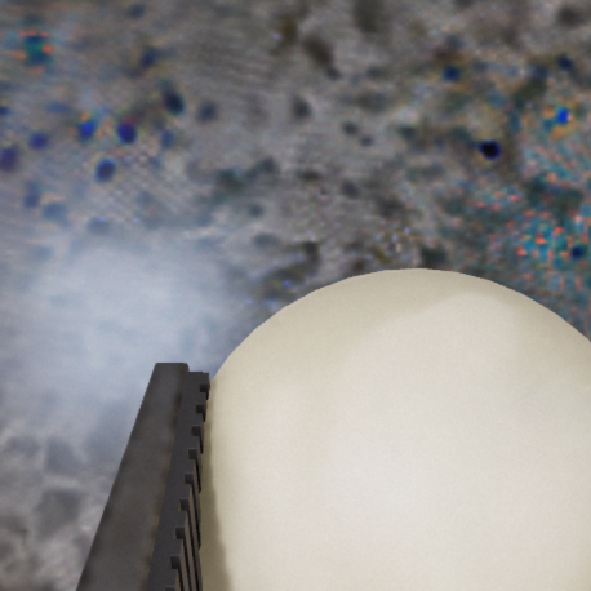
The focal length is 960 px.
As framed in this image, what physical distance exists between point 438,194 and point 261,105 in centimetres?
3.7

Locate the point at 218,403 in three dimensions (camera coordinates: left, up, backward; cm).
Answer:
(1.0, -1.4, -12.7)

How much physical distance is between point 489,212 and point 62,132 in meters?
0.081

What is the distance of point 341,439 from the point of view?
0.114m

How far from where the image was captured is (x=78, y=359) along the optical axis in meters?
0.176

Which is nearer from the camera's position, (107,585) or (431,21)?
(107,585)

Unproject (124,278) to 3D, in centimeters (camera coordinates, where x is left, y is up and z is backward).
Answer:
(3.1, 0.3, -17.8)

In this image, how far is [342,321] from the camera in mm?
124

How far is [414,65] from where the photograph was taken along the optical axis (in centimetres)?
18.1

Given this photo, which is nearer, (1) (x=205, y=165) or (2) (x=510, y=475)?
(2) (x=510, y=475)

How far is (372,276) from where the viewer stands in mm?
134

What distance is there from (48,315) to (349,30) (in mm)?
77

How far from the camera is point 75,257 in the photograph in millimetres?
178

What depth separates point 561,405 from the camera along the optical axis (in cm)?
11.7

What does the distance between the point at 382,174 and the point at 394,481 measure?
8.0cm

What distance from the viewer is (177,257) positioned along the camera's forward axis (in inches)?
7.00
